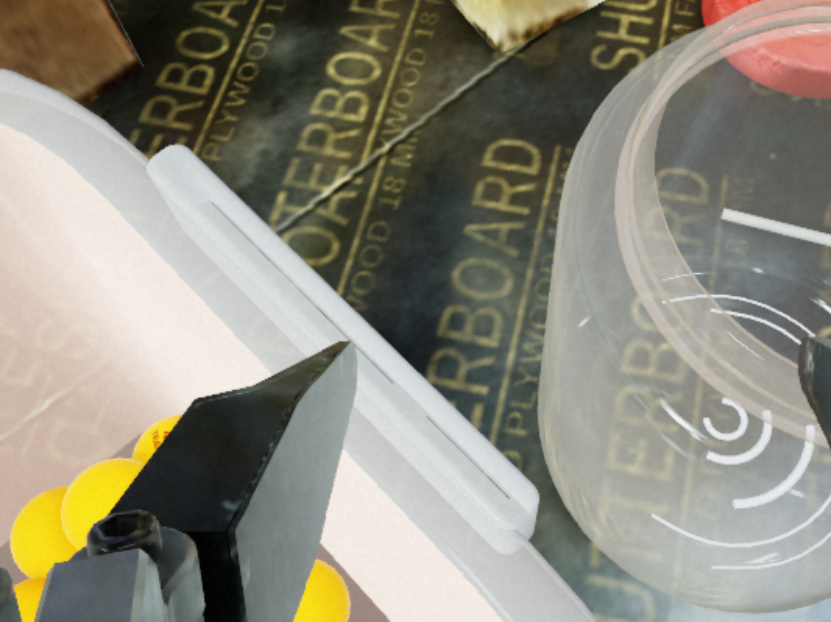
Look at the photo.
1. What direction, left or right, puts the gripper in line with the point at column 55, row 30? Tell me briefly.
Left for the point at column 55, row 30.
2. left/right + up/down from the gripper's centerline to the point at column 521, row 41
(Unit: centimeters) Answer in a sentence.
Adjust 0.2 centimetres to the left and 2.1 centimetres up.
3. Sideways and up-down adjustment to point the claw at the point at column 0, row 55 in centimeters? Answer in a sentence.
That's 26.4 centimetres to the left and 1.9 centimetres up.
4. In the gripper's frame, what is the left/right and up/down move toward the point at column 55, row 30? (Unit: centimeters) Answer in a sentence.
Aligning the claw with the point at column 55, row 30 in the end effector's frame takes 24.4 centimetres to the left and 3.0 centimetres up.
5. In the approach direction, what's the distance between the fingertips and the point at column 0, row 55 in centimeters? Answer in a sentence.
I'd say 33.4 centimetres.
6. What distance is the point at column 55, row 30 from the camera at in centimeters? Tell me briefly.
45.9 centimetres, roughly.
